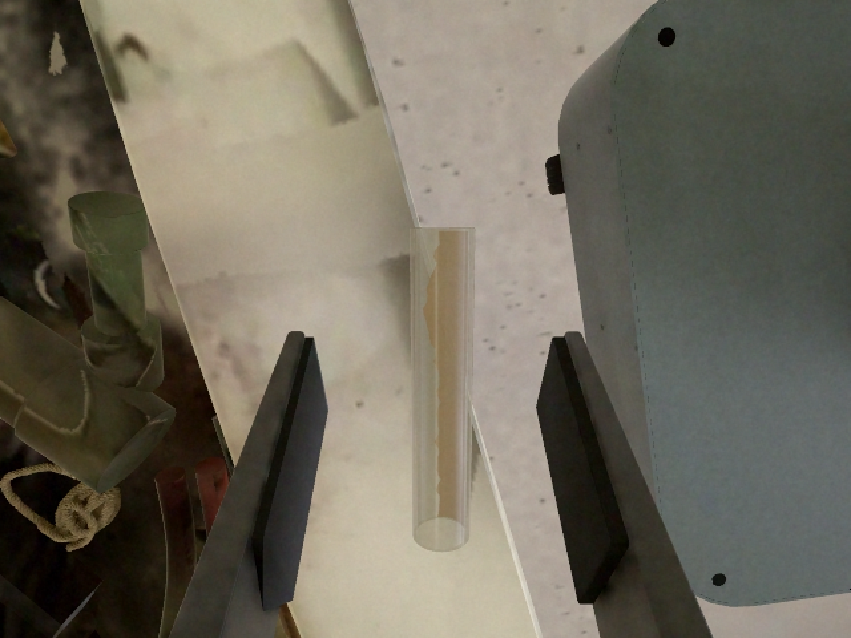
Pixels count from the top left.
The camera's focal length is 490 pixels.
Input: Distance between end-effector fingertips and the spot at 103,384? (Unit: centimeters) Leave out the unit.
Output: 14.8
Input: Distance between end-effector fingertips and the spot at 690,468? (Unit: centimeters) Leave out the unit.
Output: 35.7
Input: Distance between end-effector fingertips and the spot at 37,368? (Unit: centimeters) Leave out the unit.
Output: 16.5
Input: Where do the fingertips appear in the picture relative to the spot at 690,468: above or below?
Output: above
